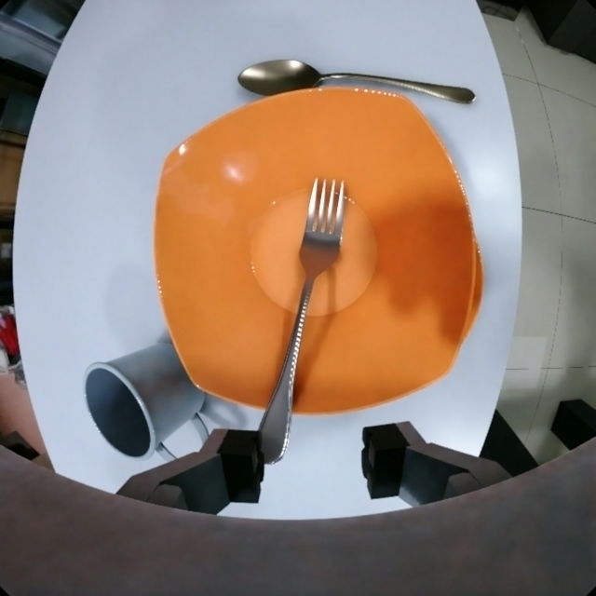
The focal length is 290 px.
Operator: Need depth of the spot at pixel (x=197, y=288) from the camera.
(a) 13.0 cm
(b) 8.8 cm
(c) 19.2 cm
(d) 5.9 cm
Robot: (c) 19.2 cm
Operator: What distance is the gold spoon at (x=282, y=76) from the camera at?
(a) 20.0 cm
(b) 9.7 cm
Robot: (a) 20.0 cm
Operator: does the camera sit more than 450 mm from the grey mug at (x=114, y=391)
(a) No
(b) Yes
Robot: (a) No
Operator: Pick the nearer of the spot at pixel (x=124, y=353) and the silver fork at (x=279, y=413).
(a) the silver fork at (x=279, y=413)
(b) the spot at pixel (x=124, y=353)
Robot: (a) the silver fork at (x=279, y=413)
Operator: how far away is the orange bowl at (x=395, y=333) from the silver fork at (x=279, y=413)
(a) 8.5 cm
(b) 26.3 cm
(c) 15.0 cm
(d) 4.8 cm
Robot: (a) 8.5 cm
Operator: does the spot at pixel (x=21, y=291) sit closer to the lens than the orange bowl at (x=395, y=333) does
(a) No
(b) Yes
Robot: (a) No
